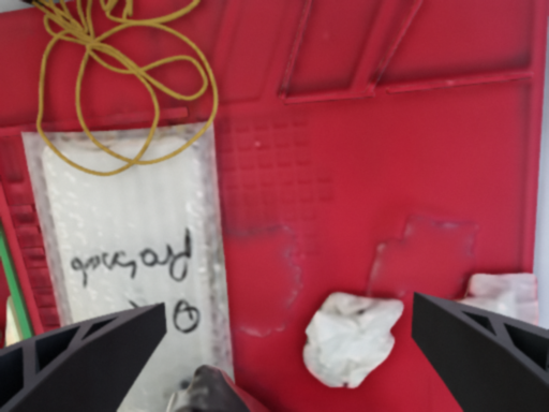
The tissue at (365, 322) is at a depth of 17 cm.
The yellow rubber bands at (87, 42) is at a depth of 17 cm.
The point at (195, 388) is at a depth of 16 cm.
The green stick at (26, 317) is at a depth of 21 cm.
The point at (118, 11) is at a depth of 16 cm.
